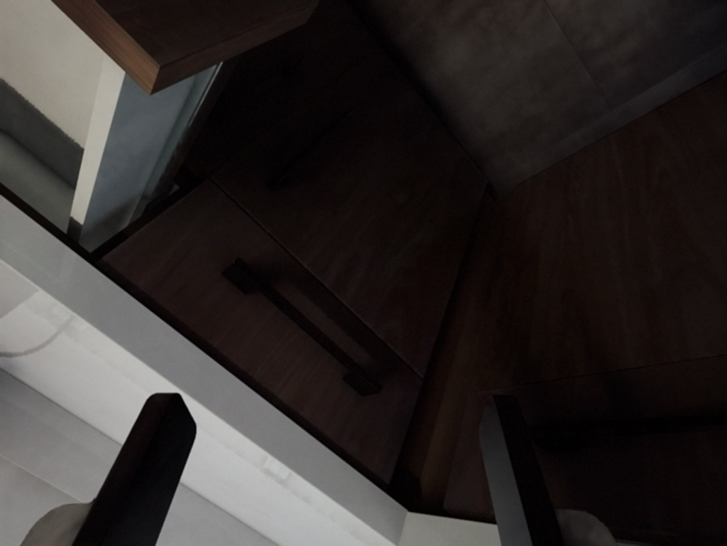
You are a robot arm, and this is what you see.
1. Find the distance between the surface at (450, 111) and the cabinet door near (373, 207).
Roughly 47.8 cm in a straight line.
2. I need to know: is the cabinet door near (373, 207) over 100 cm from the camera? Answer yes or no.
No
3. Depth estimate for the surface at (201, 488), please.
It's about 72.7 cm away.
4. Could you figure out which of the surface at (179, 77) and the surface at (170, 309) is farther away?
The more distant is the surface at (170, 309).
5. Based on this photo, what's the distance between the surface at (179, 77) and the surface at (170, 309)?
About 23.0 cm.
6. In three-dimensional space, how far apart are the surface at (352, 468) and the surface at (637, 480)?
26.1 cm
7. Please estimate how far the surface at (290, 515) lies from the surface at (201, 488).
It comes to 28.9 cm.
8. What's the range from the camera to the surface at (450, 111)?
Estimated at 92.5 cm.
